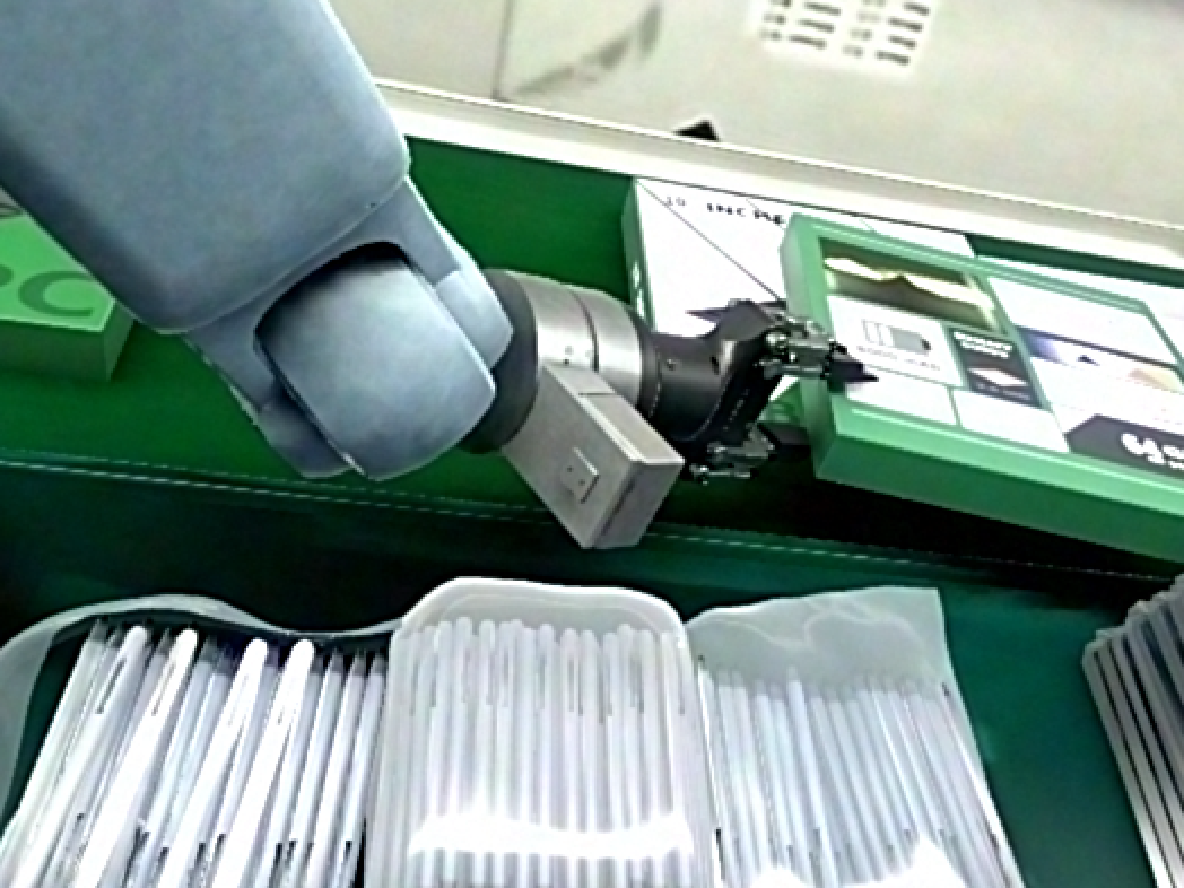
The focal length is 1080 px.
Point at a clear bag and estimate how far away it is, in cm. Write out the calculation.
Location: (545, 832)
Opposite edges: (370, 777), (707, 795)
Size in pixels = sqrt((707 - 370)^2 + (795 - 777)^2) = 337 px
Actual size ≈ 13.2 cm
Depth = focal length * actual size / size in pixels = 1080 * 13.2 / 337 = 42.3 cm
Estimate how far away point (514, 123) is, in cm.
88.1
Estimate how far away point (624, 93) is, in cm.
87.2
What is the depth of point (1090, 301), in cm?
74.8
